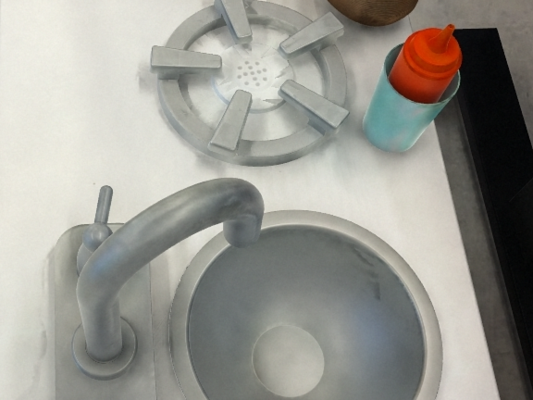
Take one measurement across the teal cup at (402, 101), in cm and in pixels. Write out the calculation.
Physical span ≈ 4.2 cm
Edges: (374, 87), (435, 117)
Apparent span = sqrt((435 - 374)^2 + (117 - 87)^2) = 68 px
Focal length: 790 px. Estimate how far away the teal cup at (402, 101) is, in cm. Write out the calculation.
Depth = focal length * physical span / apparent span = 790 * 4.2 / 68 = 48.8 cm
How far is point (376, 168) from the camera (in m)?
0.531
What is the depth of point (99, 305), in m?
0.350
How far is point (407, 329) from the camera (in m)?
0.498
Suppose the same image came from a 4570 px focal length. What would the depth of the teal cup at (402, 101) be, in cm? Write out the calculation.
Depth = focal length * physical span / apparent span = 4570 * 4.2 / 68 = 282.3 cm
